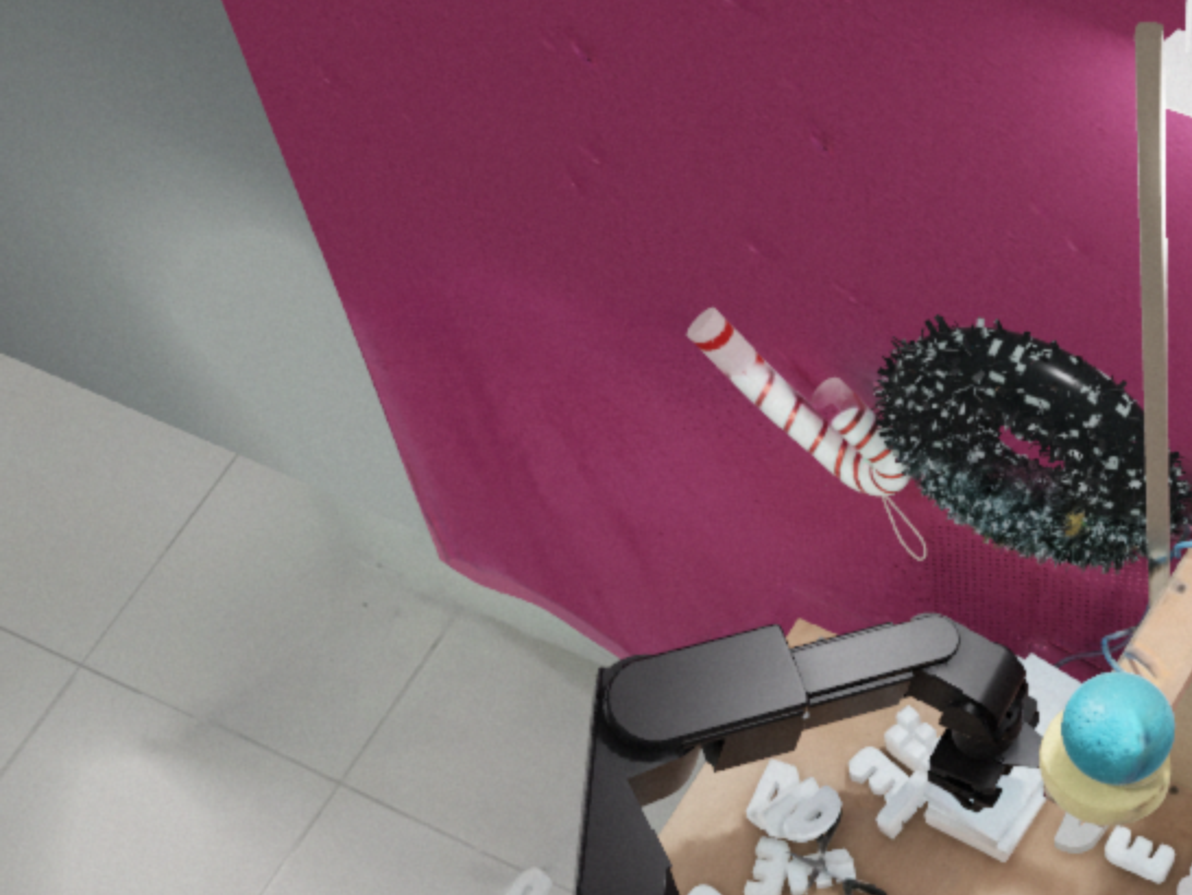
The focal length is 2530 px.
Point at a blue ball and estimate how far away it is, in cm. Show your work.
Position in the image: (1129, 749)
Edges: (1117, 672), (1117, 785)
Apparent span = 785 - 672 = 113 px
Actual span ~ 8.9 cm
Distance from the camera = focal length * actual span / apparent span = 2530 * 8.9 / 113 = 199.3 cm
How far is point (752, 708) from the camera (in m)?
2.093
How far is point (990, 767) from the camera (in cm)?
226.2
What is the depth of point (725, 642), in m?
2.113
